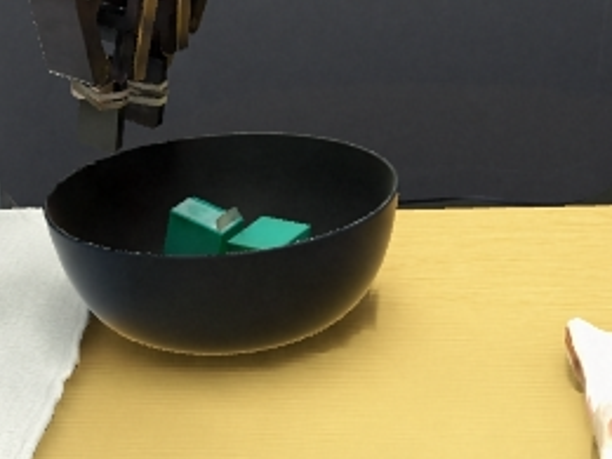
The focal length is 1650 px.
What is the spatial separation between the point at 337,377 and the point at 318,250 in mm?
61

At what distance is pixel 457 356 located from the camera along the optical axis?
0.766 m

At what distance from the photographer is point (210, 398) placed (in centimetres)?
74.2

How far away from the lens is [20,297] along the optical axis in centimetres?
85.7

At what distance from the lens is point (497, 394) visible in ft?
2.389

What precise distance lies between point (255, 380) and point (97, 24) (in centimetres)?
18.2

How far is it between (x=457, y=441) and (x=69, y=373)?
0.615ft

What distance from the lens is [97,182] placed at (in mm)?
851

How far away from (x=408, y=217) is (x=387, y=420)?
0.240 metres

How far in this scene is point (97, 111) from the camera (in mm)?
802

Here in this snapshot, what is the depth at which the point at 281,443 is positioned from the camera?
699mm

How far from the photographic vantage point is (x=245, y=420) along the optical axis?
0.721 m

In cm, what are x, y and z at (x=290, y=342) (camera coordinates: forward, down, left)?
(77.6, 5.3, 0.7)

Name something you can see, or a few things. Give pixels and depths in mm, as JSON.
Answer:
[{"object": "black bowl", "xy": [144, 293], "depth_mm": 740}]

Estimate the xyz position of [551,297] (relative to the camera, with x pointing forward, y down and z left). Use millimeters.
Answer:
(820, 34, -123)
